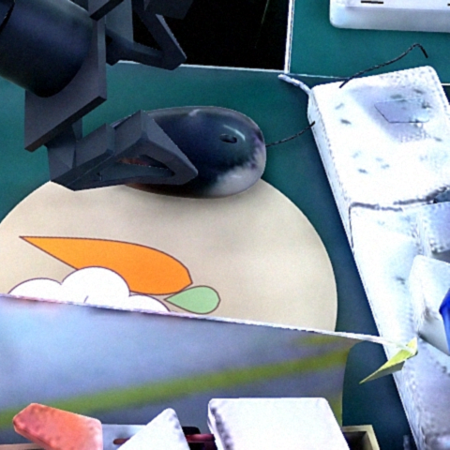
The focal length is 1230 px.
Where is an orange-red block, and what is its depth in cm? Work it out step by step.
Position in the image: (41, 417)
Edge pixels: (13, 419), (103, 442)
Span in pixels = √((103 - 13)² + (442 - 419)²) = 93 px
True span ≈ 4.5 cm
Depth = focal length · true span / span in pixels = 1230 · 4.5 / 93 = 59.5 cm
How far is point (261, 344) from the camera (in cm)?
61.5
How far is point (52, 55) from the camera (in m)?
0.68
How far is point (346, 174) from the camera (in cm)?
77.2
